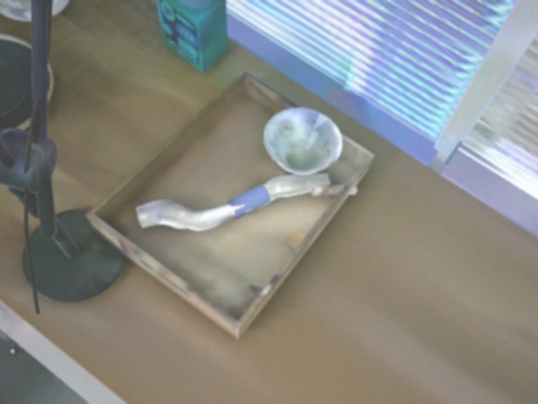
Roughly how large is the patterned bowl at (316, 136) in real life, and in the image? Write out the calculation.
True span ≈ 13.5 cm
Edge pixels: (264, 140), (342, 140)
Apparent span = 342 - 264 = 78 px
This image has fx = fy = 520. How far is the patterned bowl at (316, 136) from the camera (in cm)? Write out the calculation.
Distance = focal length × true span / apparent span = 520 × 13.5 / 78 = 90.0 cm
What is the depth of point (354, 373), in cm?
79.7
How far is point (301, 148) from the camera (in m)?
0.946
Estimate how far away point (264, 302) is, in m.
0.790
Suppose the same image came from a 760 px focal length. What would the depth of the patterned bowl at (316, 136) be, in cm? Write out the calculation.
Distance = focal length × true span / apparent span = 760 × 13.5 / 78 = 131.5 cm
